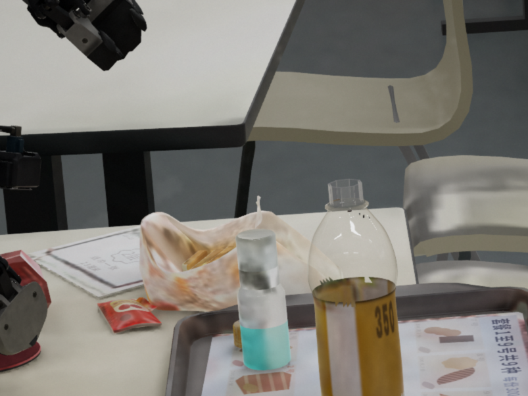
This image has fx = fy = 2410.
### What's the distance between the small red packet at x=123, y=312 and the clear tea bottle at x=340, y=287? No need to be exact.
about 0.4 m

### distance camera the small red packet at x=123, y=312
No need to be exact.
about 2.0 m

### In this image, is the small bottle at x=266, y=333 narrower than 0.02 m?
no

